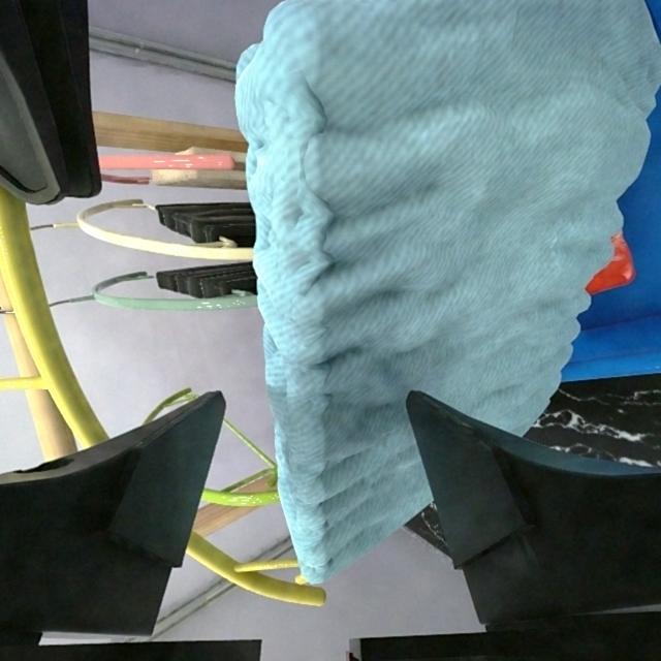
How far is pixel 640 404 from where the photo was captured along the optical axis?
14.26 inches

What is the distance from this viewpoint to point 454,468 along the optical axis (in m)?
0.10

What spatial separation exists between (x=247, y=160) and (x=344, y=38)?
0.05 meters

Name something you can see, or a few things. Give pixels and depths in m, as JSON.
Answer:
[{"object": "pink hanger", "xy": [103, 163], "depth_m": 0.282}, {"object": "pale green hanger", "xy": [143, 304], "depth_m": 0.317}, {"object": "lime green hanger", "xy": [230, 499], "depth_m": 0.280}, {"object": "cream hanger", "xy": [170, 249], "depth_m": 0.297}, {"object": "yellow hanger", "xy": [54, 371], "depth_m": 0.125}]

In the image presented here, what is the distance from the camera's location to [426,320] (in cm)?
13.2

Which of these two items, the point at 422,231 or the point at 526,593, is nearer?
the point at 526,593

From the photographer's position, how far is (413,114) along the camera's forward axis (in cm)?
9.5

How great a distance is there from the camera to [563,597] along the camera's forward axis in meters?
0.06

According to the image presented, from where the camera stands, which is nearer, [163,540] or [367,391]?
[163,540]

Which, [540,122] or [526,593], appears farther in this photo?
[540,122]

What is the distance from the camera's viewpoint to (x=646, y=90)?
17.3 cm

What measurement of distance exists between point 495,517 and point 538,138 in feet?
0.46

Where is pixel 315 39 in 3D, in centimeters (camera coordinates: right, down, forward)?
(-0.3, -6.3, 6.8)

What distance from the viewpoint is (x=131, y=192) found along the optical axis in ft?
2.21

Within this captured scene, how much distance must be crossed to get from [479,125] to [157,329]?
0.74 m

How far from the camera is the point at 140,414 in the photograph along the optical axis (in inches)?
26.86

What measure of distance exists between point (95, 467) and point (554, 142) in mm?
193

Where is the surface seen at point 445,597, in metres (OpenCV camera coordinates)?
(0.246, 0.570, 0.664)
